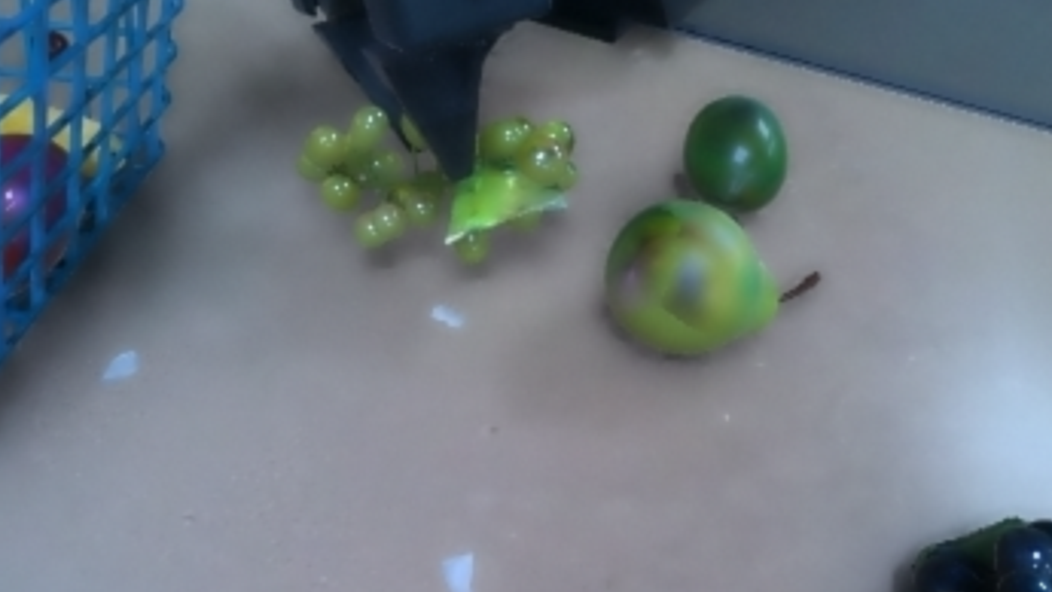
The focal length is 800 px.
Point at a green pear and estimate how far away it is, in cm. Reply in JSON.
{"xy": [681, 260], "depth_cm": 33.0}
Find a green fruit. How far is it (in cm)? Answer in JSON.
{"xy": [742, 135], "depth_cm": 43.0}
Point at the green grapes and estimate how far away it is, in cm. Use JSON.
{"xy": [510, 187], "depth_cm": 36.7}
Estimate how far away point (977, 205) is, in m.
0.49
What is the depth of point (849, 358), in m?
0.37
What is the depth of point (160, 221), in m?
0.42
